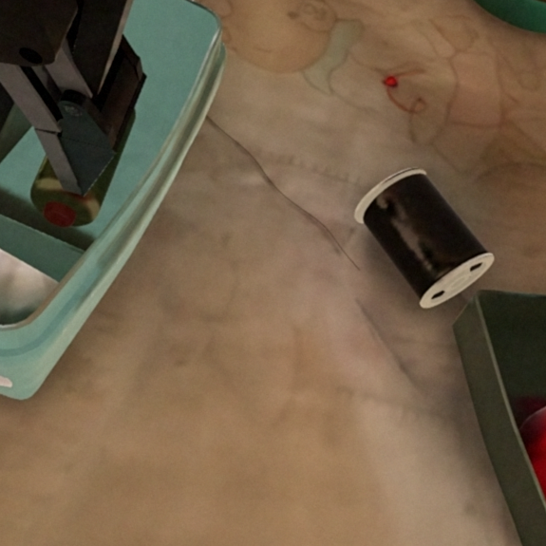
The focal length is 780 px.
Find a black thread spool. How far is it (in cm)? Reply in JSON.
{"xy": [434, 249], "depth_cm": 28.3}
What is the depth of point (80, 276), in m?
0.22
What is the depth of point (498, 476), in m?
0.27
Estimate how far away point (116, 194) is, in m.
0.30
